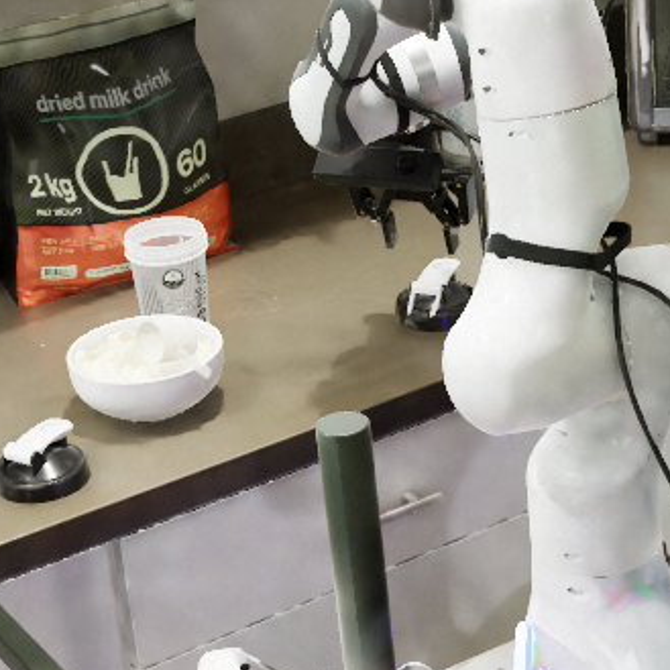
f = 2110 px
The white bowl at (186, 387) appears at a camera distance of 7.1 ft.
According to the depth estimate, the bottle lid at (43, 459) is 6.8 ft from the camera.
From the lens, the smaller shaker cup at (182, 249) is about 7.5 ft away.
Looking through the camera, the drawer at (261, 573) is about 7.2 ft away.
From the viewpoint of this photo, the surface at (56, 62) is 8.1 ft away.
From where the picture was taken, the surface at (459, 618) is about 7.8 ft away.
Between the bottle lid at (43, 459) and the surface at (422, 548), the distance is 1.5 ft.
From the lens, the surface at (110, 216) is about 8.2 ft away.
